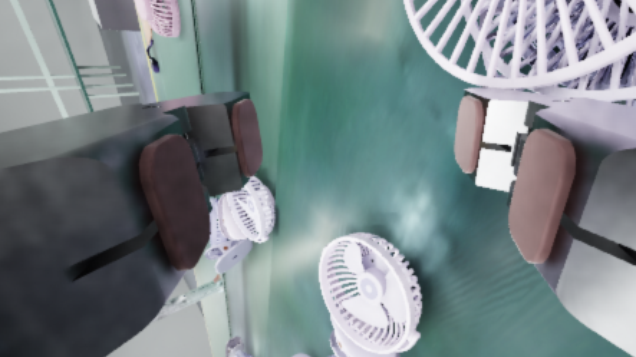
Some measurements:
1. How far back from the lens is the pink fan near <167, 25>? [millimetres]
approx. 748mm
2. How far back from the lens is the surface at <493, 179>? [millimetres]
approx. 104mm
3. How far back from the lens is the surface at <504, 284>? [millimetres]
approx. 232mm
